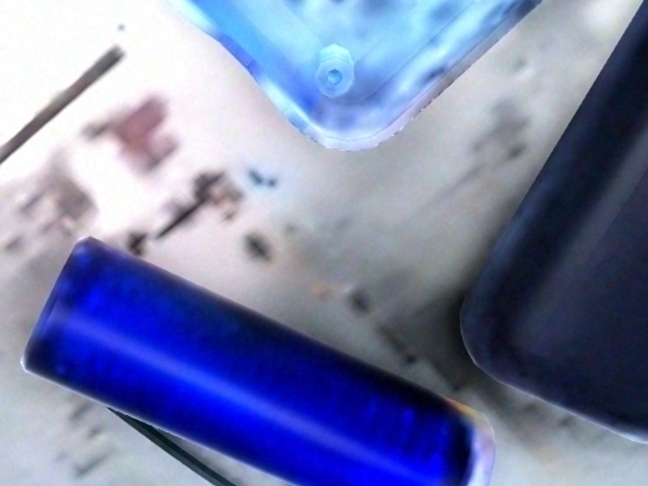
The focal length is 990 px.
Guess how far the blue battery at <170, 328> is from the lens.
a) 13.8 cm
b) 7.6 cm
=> a) 13.8 cm
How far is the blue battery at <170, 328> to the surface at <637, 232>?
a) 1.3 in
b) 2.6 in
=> b) 2.6 in
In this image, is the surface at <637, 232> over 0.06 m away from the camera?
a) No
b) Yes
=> b) Yes
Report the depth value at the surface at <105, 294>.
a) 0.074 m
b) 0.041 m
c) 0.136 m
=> c) 0.136 m
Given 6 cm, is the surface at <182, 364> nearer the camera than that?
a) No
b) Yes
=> a) No
